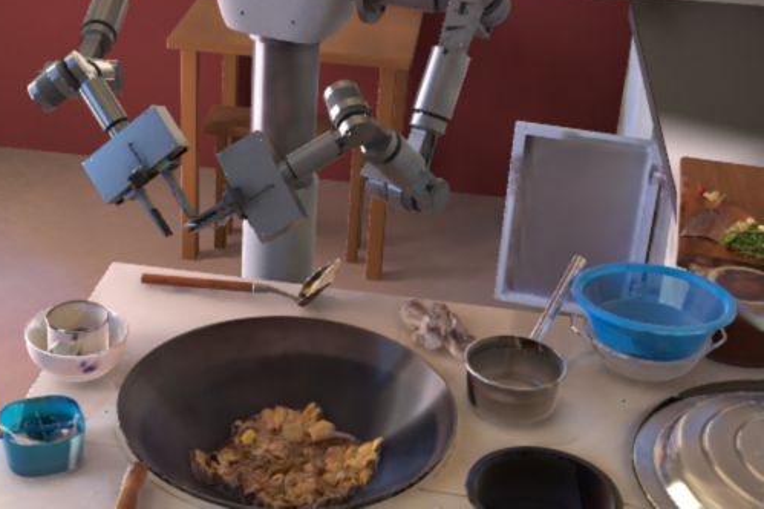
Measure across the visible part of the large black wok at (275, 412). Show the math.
Physical size ≈ 57.4 cm
Endpoints: (116, 412), (457, 412)
Size in the image = 457 - 116 = 341 px
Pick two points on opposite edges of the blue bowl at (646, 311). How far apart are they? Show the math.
Physical size ≈ 25.6 cm
Endpoints: (575, 301), (729, 323)
Size in the image = √((729 - 575)² + (323 - 301)²) = 156 px
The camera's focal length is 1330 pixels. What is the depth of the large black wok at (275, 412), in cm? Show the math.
Depth = focal length · physical size / size in the image = 1330 · 57.4 / 341 = 223.9 cm
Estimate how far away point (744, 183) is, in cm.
305.0
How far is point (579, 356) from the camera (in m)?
2.42
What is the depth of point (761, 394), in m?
2.25
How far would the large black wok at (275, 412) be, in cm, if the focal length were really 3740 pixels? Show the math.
Depth = focal length · physical size / size in the image = 3740 · 57.4 / 341 = 629.5 cm
